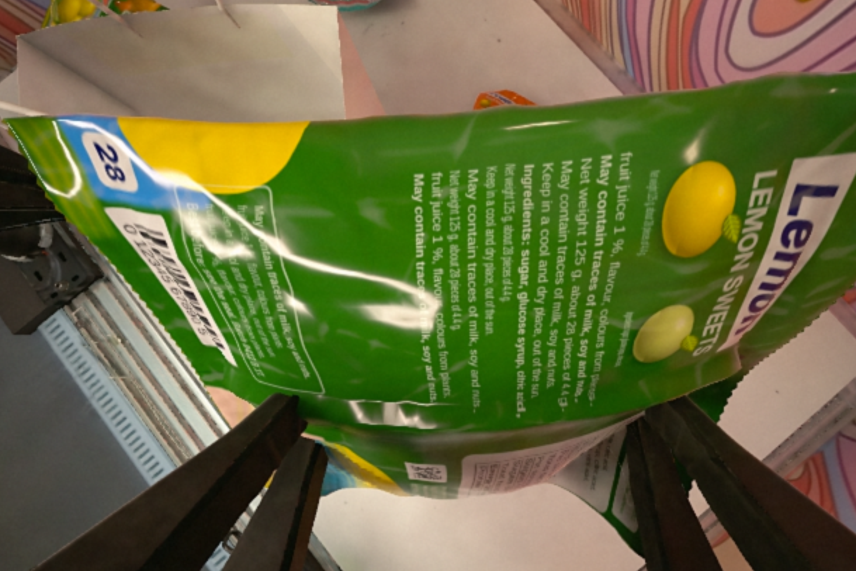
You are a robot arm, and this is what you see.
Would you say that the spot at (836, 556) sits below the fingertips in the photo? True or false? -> true
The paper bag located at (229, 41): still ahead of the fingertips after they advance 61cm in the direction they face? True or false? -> false
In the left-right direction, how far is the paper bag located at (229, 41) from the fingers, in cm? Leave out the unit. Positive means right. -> -18.1
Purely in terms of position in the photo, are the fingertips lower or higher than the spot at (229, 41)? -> lower
